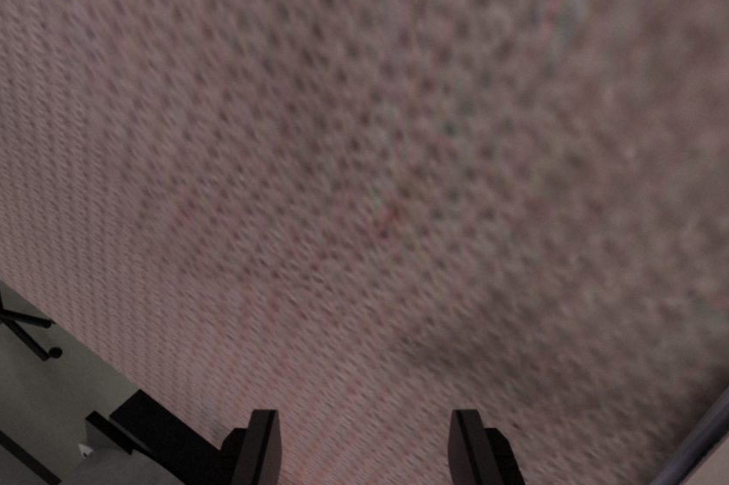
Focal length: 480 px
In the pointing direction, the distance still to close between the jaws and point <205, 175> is 2.8 in.
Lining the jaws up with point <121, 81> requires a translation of 3.4 in left and 3.6 in up.
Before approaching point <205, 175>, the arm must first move 2.3 in left and 2.4 in up.
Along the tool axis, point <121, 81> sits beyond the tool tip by 3.2 in.
